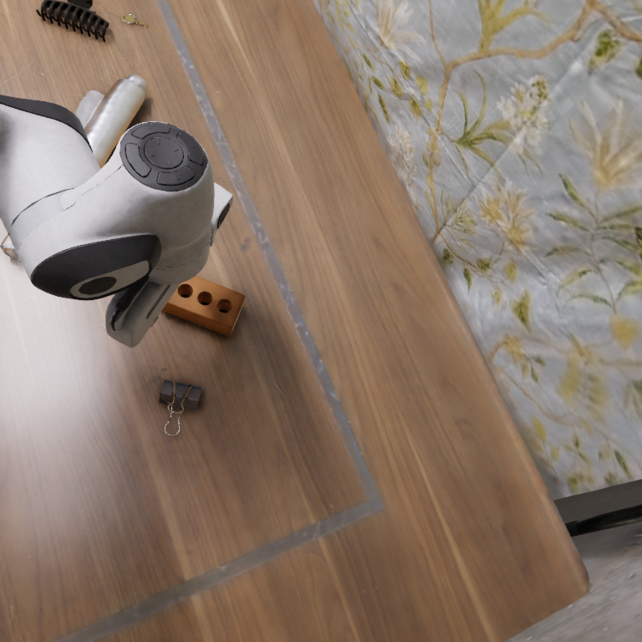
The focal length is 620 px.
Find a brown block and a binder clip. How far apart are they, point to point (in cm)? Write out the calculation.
Brown block: at (226, 323), depth ≈ 85.1 cm
Binder clip: at (173, 395), depth ≈ 81.4 cm
Gap in the image plane ≈ 11.4 cm
Depth gap = 85.1 - 81.4 = 3.7 cm
Distance = √(gap in the image plane² + depth gap²) = √(11.4² + 3.7²) = 12.0 cm
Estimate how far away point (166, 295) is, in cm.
69.6
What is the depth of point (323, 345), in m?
0.916
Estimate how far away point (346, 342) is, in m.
0.926
